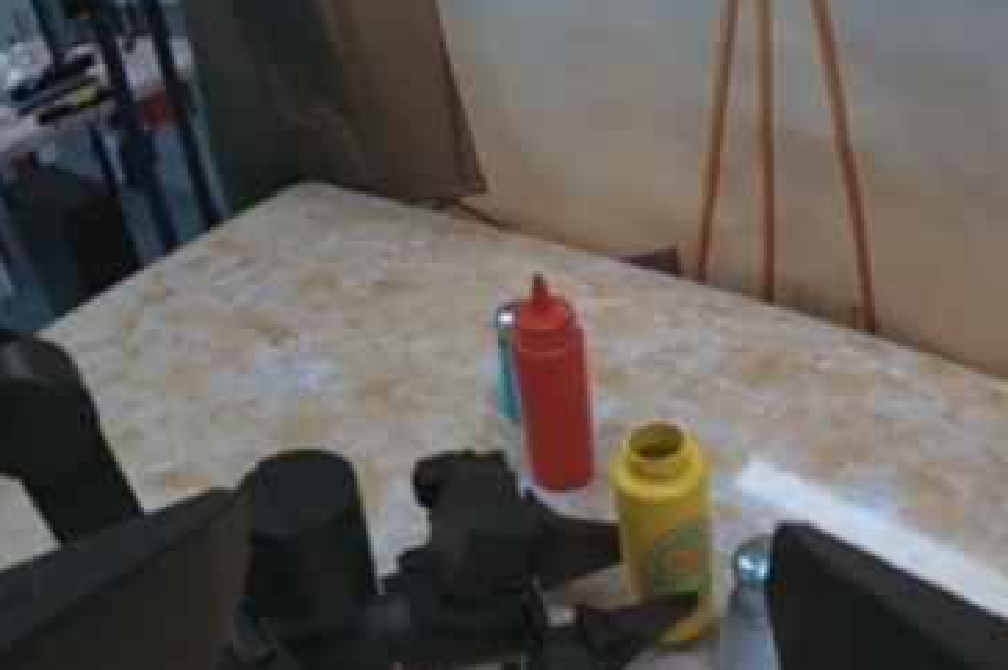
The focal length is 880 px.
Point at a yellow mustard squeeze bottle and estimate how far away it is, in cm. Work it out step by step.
Location: (660, 485)
Opposite edges: (620, 533), (711, 529)
Apparent size = √((711 − 620)² + (533 − 529)²) = 91 px
Real size ≈ 4.5 cm
Distance from the camera = focal length × real size / apparent size = 880 × 4.5 / 91 = 43.5 cm
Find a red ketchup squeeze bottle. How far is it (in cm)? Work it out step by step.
Location: (569, 411)
Opposite edges: (520, 416), (589, 406)
Apparent size = √((589 − 520)² + (416 − 406)²) = 70 px
Real size ≈ 4.4 cm
Distance from the camera = focal length × real size / apparent size = 880 × 4.4 / 70 = 55.3 cm
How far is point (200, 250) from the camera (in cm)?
97.6
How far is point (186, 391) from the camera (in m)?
0.741
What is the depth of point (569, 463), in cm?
57.0
